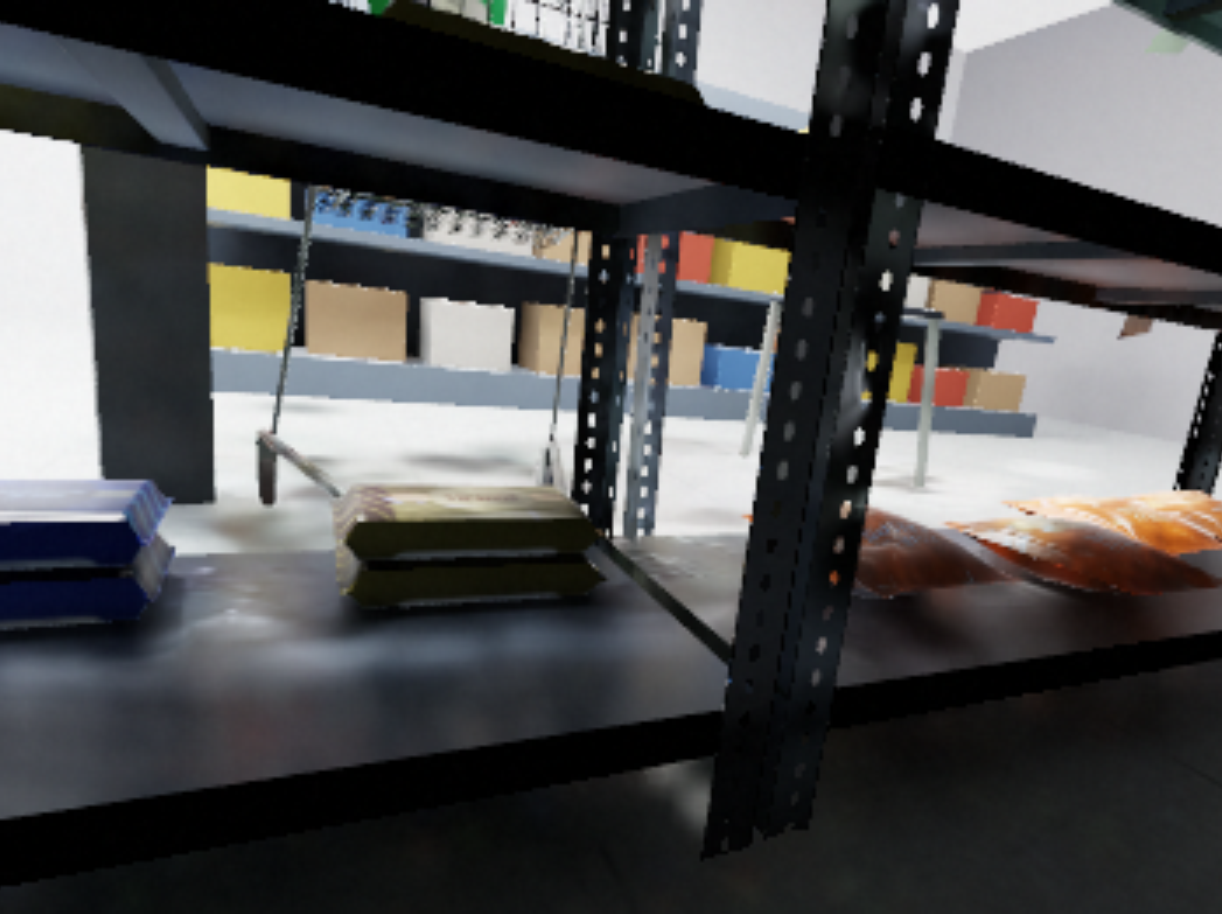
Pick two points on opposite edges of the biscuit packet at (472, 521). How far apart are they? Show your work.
Physical size ≈ 21.1 cm
Edges: (332, 521), (590, 521)
Size in pixels = 590 - 332 = 258 px
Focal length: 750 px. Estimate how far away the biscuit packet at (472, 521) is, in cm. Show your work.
Depth = focal length * physical size / size in pixels = 750 * 21.1 / 258 = 61.3 cm
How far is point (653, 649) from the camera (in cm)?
59.3
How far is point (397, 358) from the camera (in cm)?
249.8
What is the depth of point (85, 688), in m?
0.45
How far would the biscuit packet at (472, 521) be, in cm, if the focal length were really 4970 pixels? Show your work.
Depth = focal length * physical size / size in pixels = 4970 * 21.1 / 258 = 406.5 cm
